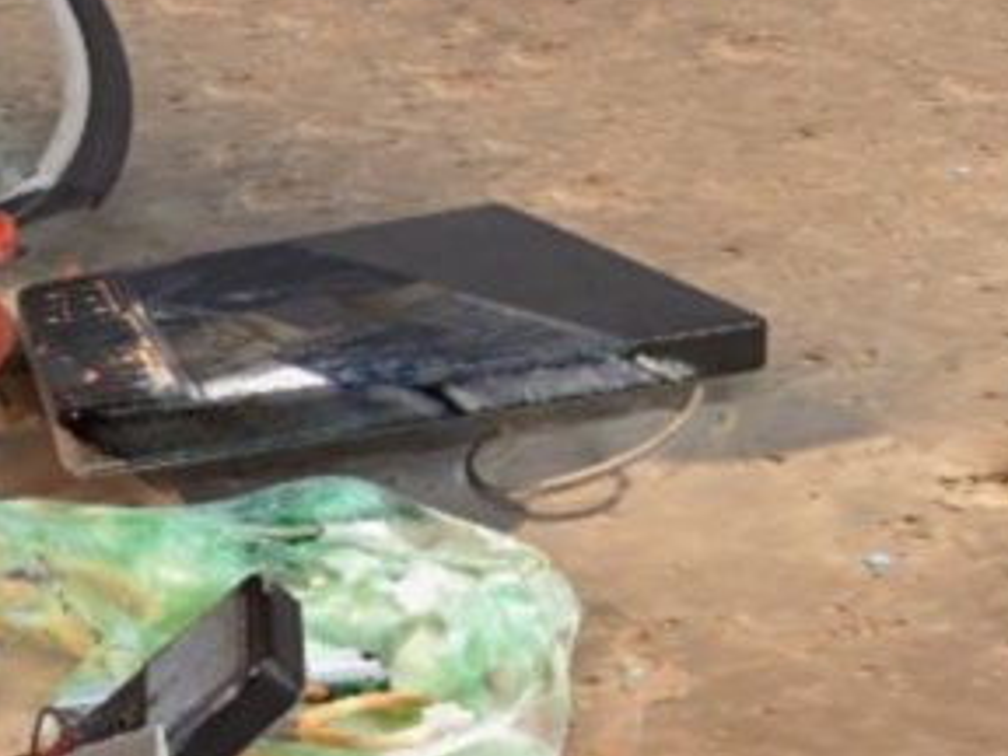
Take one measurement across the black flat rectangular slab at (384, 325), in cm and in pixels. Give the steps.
Actual span ≈ 46.9 cm
Edge pixels: (35, 380), (677, 280)
Span in pixels = √((677 − 35)² + (380 − 280)²) = 650 px
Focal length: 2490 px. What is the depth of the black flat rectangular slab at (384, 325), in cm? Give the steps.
Distance = focal length × actual span / span in pixels = 2490 × 46.9 / 650 = 179.7 cm
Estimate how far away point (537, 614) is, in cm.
146.6
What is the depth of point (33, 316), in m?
1.789
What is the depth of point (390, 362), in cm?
168.6
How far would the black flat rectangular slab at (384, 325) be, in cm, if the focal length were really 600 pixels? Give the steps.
Distance = focal length × actual span / span in pixels = 600 × 46.9 / 650 = 43.3 cm
